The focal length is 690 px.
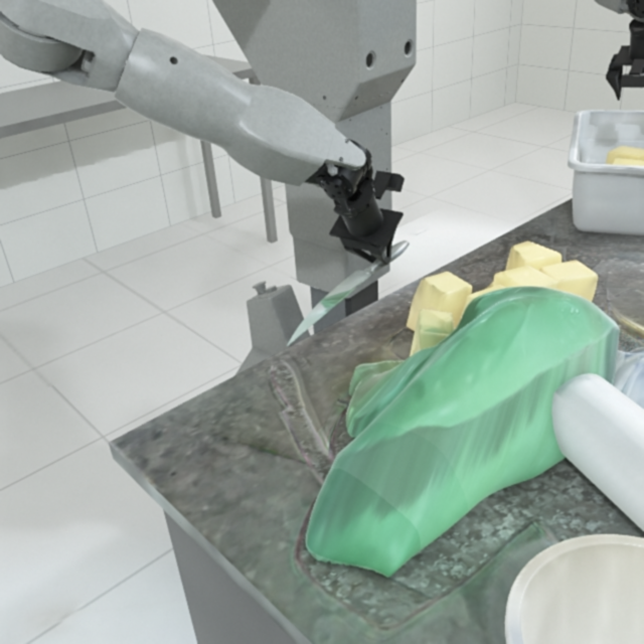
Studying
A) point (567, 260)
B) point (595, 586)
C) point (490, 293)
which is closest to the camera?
point (595, 586)

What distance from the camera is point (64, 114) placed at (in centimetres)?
268.4

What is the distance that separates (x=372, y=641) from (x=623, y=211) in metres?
1.049

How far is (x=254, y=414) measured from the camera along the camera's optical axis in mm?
1007

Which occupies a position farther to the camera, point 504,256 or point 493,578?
point 504,256

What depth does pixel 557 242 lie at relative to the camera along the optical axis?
1.427 m

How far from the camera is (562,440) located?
2.756 feet

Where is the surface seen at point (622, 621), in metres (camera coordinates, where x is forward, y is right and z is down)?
(0.605, 0.262, 0.261)

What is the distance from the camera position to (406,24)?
4.212 ft

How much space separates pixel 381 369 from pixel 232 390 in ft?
0.752

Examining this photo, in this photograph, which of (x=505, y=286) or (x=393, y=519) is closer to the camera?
(x=393, y=519)

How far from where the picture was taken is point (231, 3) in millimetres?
1347

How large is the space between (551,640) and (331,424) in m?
0.435

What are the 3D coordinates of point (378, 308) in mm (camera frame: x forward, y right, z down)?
(1243, 102, -24)

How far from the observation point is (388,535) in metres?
0.750

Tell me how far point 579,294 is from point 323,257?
0.561 meters

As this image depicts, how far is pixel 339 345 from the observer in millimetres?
1148

